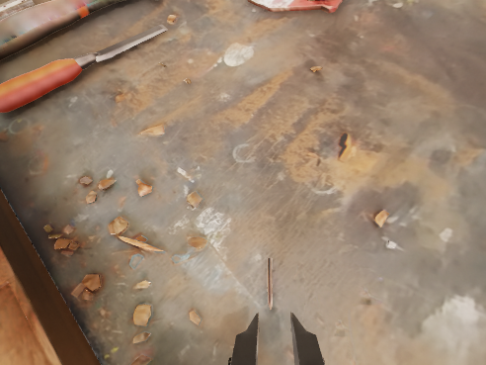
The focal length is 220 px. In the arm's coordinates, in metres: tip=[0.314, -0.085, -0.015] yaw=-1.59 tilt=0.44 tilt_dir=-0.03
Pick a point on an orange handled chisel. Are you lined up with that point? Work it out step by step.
Orange handled chisel: at (21, 87)
Going straight down, the gripper lands at: (272, 306)
Gap right in the image: about -0.295 m
Gap up in the image: about 0.234 m
Image right, in the arm's axes = (cos(yaw), sin(yaw)) = (cos(-1.59), sin(-1.59)) = (-0.019, -1.000)
Image up, in the arm's axes = (-sin(yaw), cos(yaw)) = (1.000, -0.019)
Move = gap right * image right + gap up * image up = -0.295 * (-0.019, -1.000) + 0.234 * (1.000, -0.019) = (0.240, 0.291) m
Target = tip + move = (0.314, -0.085) + (0.240, 0.291) = (0.554, 0.206) m
Length of the move = sqrt(0.240^2 + 0.291^2) = 0.377 m
Lined up (within 0.02 m)? 0.377 >= 0.02, so no
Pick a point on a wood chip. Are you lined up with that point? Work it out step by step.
Wood chip: at (139, 319)
Going straight down, the gripper lands at: (272, 306)
Gap right in the image: about -0.119 m
Gap up in the image: about -0.010 m
Image right, in the arm's axes = (cos(yaw), sin(yaw)) = (cos(-1.59), sin(-1.59)) = (-0.019, -1.000)
Image up, in the arm's axes = (-sin(yaw), cos(yaw)) = (1.000, -0.019)
Move = gap right * image right + gap up * image up = -0.119 * (-0.019, -1.000) + (-0.010) * (1.000, -0.019) = (-0.008, 0.119) m
Target = tip + move = (0.314, -0.085) + (-0.008, 0.119) = (0.306, 0.034) m
Length of the move = sqrt((-0.008)^2 + 0.119^2) = 0.119 m
Lined up (within 0.02 m)? 0.119 >= 0.02, so no
